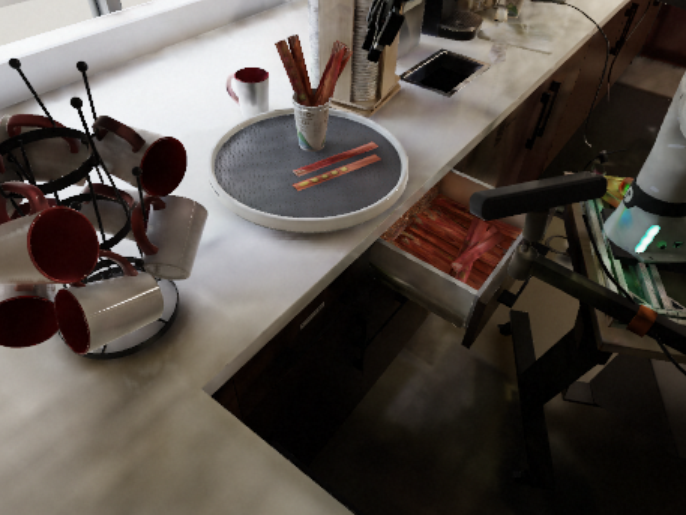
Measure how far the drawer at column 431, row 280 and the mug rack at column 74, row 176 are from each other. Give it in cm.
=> 68.8
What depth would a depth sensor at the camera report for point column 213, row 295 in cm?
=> 86.3
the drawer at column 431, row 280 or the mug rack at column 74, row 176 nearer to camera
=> mug rack
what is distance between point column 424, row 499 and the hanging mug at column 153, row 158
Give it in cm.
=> 123.8
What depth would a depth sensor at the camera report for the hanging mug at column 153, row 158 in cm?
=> 73.5
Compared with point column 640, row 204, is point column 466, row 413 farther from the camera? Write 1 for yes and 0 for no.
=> 1
